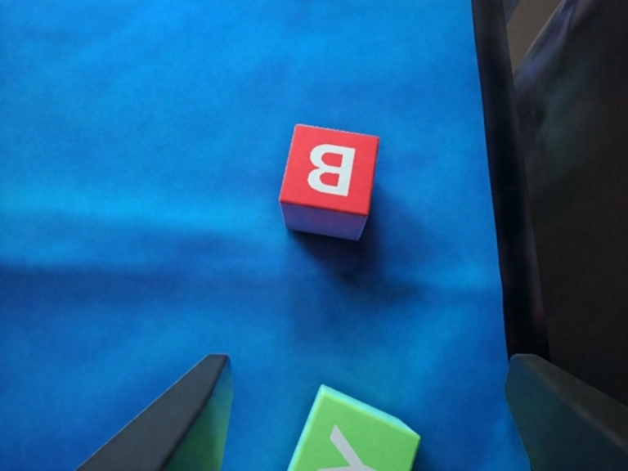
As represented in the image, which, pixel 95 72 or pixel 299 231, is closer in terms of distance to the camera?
pixel 299 231

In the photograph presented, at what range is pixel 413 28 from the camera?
0.18 meters

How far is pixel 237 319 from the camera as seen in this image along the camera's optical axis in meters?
0.15

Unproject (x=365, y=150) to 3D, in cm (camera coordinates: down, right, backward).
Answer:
(-2.9, 1.7, -13.2)

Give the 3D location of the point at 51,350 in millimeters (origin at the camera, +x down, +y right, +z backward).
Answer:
(43, -97, -143)

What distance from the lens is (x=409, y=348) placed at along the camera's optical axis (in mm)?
142

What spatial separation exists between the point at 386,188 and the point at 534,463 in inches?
4.36

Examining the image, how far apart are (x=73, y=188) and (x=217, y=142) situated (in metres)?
0.06

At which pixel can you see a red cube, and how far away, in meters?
[321,175], 0.129 meters

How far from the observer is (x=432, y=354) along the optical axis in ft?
0.46

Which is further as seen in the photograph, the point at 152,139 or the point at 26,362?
the point at 152,139

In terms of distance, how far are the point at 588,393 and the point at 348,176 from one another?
0.287 ft

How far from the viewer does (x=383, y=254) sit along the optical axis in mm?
153

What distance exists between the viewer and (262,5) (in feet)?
0.62

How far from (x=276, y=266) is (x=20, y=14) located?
0.591 ft

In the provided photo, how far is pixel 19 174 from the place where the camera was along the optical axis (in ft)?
0.54

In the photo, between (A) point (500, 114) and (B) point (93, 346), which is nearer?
(B) point (93, 346)

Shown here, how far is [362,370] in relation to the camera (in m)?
0.14
